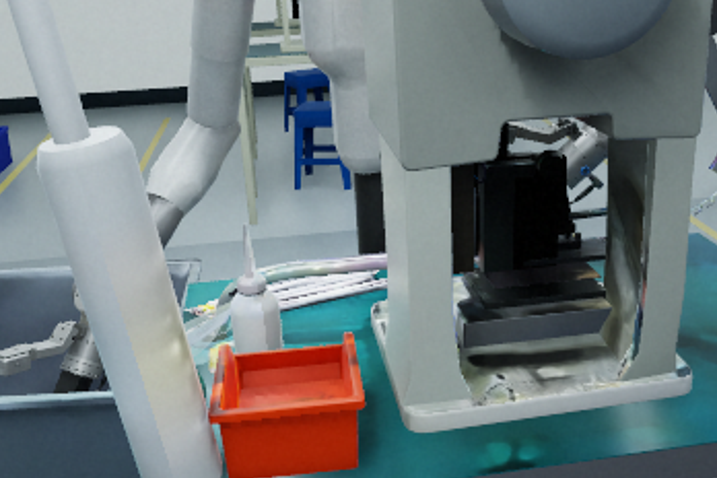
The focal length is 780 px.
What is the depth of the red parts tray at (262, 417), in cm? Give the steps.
True size ≈ 13.7 cm
Edge pixels: (208, 415), (364, 400)
Apparent size = √((364 − 208)² + (415 − 400)²) = 157 px
Distance from the camera = focal length × true size ÷ apparent size = 780 × 13.7 ÷ 157 = 68.1 cm
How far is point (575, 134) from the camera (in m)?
1.113
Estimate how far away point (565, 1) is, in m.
0.587
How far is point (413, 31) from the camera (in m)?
0.655
